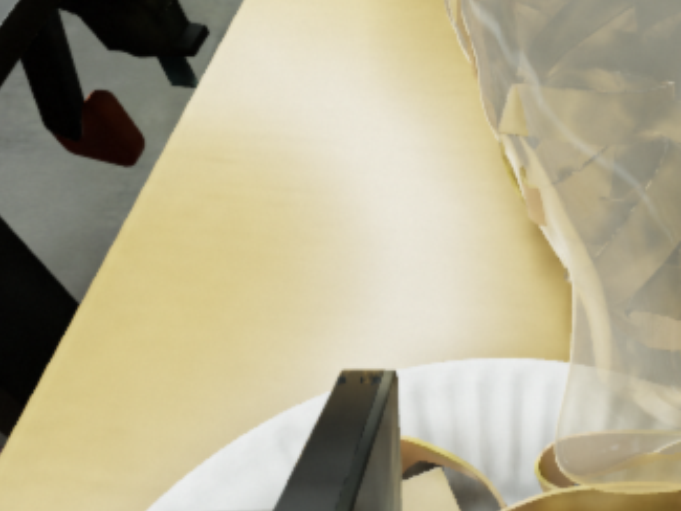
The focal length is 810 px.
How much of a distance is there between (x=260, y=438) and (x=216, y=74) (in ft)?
0.584

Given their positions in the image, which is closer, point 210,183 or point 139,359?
point 139,359

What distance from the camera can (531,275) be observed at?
25.0 centimetres

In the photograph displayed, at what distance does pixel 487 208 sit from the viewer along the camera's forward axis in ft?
0.887

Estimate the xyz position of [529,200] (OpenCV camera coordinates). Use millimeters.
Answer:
(49, -15, 206)

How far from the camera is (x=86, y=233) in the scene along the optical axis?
4.515ft

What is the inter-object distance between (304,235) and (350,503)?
215 mm

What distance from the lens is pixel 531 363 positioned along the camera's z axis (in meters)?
0.212

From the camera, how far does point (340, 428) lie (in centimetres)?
8.3

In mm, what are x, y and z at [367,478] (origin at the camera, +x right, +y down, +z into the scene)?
(3, 21, 76)

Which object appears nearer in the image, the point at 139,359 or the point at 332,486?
the point at 332,486

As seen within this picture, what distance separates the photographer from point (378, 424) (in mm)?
84

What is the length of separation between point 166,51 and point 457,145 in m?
0.249

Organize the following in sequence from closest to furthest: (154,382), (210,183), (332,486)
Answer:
(332,486), (154,382), (210,183)

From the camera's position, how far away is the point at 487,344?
0.784 feet

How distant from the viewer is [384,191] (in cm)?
28.6

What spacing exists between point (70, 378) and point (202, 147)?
9.8cm

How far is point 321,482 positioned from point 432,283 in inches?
7.38

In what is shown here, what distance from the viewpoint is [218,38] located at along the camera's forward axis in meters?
1.617

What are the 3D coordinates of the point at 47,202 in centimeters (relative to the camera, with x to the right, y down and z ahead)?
(-46.4, -8.7, 144.2)

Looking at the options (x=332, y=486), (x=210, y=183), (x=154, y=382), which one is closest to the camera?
(x=332, y=486)

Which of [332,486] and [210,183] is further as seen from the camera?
[210,183]

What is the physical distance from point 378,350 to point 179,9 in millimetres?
302
